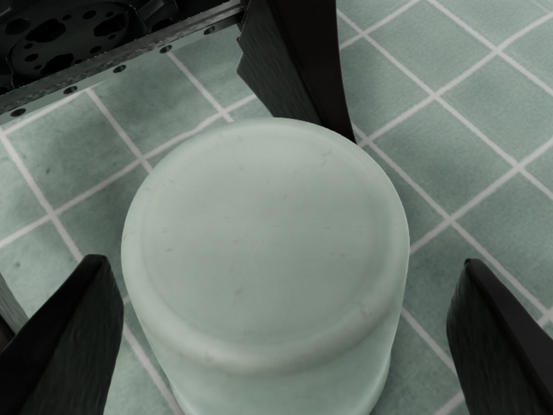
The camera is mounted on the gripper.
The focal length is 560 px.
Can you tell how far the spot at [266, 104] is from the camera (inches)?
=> Roughly 7.5 in.
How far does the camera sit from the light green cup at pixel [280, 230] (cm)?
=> That's 11.5 cm.
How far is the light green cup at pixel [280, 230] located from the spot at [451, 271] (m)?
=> About 0.105 m.
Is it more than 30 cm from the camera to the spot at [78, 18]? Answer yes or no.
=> no
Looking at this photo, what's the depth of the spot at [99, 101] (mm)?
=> Its depth is about 239 mm.
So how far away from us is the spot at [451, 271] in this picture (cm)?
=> 19.7 cm.
